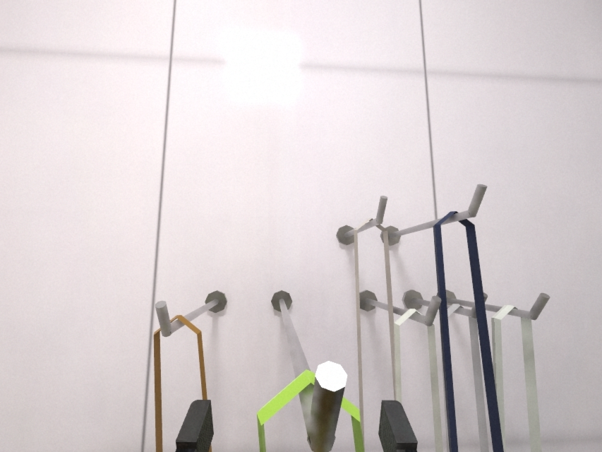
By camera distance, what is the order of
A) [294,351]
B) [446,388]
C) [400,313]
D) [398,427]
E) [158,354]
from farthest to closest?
[400,313] → [446,388] → [158,354] → [294,351] → [398,427]

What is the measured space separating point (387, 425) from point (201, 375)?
178 mm

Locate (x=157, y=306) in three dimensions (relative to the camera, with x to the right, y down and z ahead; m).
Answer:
(-0.105, 0.058, 0.204)

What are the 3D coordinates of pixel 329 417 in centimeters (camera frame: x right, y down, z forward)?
(0.7, 4.8, 7.2)

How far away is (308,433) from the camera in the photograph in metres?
0.081

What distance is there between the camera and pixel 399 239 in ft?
1.490

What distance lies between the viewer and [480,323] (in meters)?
0.288

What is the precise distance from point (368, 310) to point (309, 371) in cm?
34.0

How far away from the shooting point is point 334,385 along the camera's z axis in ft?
0.223

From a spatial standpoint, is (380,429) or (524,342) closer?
(380,429)

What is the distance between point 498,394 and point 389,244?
219 millimetres

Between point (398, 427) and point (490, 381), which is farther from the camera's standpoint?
point (490, 381)

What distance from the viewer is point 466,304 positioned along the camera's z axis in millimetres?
398

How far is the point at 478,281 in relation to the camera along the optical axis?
291 mm

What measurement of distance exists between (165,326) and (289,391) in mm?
144

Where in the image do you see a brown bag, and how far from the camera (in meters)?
[157, 417], 0.232 meters

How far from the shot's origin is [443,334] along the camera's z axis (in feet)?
0.916

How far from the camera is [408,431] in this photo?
0.106 metres

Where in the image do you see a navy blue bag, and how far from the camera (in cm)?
[497,424], 26.8 cm
